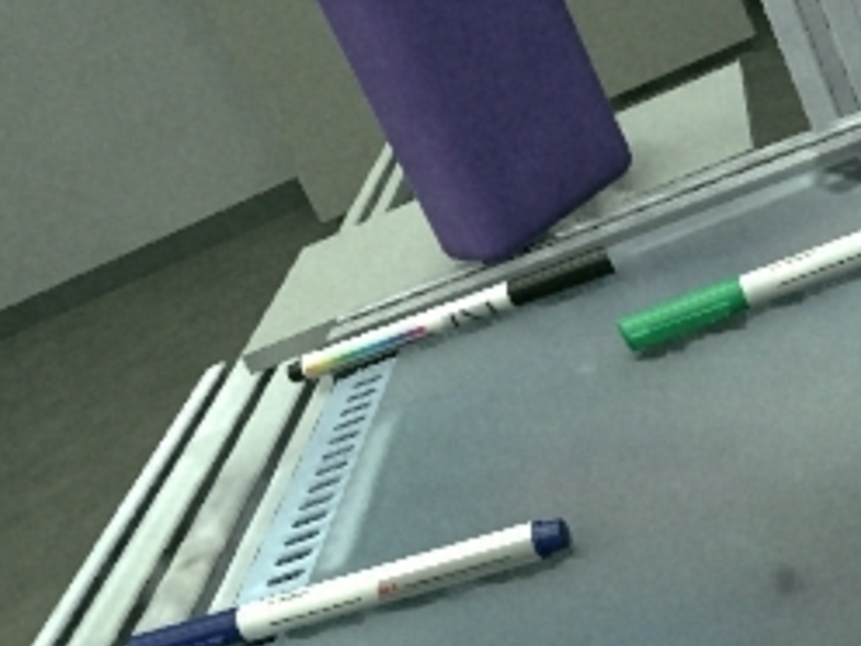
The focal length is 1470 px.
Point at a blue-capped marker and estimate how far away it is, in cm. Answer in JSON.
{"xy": [272, 609], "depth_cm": 41.5}
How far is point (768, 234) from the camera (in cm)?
50.4
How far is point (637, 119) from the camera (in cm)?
67.7
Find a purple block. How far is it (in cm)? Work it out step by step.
Position in the image: (484, 19)
Endpoints: (372, 114), (572, 14)
Span in pixels = √((572 − 372)² + (114 − 14)²) = 224 px
Physical span ≈ 8.9 cm
Depth = focal length × physical span ÷ span in pixels = 1470 × 8.9 ÷ 224 = 58.4 cm
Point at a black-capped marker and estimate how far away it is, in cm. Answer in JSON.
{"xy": [456, 310], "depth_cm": 55.9}
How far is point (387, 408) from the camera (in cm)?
53.3
